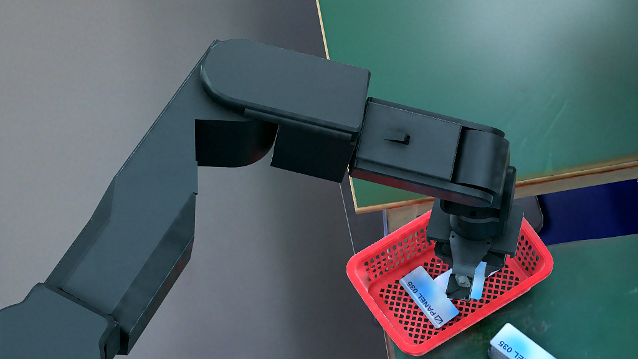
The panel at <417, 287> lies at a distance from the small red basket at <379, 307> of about 0.06 metres.
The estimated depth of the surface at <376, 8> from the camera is 1.86 metres.
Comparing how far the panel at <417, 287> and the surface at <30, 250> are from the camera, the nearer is the panel at <417, 287>.
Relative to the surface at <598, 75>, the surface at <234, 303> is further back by 0.68 metres.
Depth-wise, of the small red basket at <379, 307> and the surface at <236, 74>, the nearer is the surface at <236, 74>.
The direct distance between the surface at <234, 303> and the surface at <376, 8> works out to 0.80 metres.
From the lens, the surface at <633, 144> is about 1.71 metres away.
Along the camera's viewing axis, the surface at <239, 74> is 1.24 metres out.
